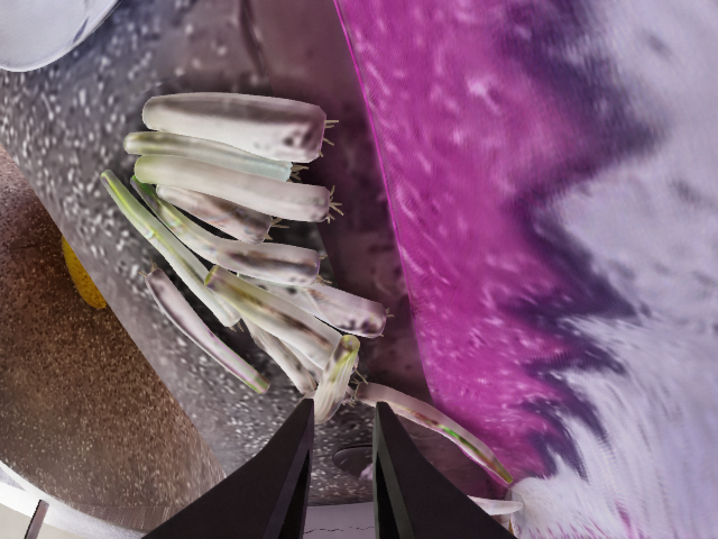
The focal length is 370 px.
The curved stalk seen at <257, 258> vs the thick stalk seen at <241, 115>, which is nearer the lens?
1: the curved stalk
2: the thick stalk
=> 2
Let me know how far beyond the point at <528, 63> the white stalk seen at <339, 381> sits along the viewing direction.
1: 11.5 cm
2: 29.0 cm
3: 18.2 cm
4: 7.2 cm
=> 4
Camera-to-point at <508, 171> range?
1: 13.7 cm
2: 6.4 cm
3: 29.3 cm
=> 2
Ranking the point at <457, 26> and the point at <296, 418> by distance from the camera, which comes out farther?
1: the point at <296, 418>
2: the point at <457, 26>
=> 1
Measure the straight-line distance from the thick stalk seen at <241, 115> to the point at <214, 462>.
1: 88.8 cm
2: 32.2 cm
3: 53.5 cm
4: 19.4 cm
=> 2
